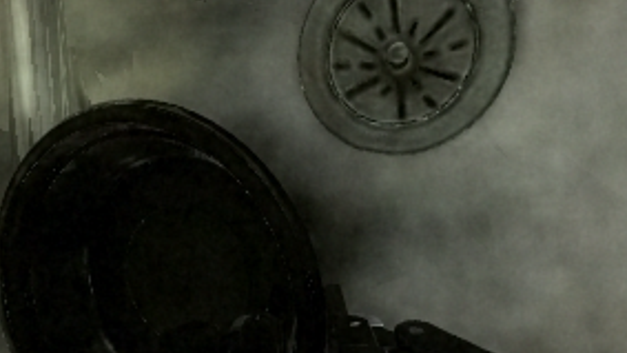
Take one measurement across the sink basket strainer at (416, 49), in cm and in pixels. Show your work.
Real size ≈ 8.2 cm
Edges: (327, 49), (476, 49)
Size in the image = 476 - 327 = 149 px
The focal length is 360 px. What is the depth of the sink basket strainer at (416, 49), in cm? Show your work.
Depth = focal length × real size / size in the image = 360 × 8.2 / 149 = 19.8 cm
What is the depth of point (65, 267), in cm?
21.2
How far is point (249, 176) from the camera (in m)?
0.14
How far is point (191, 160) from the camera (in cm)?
19.4
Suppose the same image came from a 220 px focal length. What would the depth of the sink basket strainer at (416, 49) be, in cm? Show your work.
Depth = focal length × real size / size in the image = 220 × 8.2 / 149 = 12.1 cm
